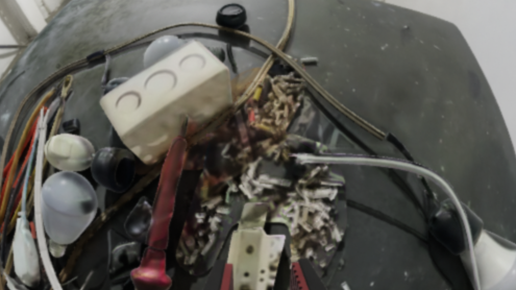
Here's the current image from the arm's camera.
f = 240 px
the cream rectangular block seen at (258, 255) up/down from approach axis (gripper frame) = 0.017 metres down
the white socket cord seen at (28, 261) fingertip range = 0.226 metres
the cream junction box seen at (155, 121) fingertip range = 0.129 metres
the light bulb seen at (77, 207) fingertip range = 0.148 metres
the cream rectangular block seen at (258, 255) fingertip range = 0.063 metres
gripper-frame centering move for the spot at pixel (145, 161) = 0.095 metres left and 0.042 metres up
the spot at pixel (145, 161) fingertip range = 0.144 metres
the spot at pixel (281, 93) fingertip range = 0.178 metres
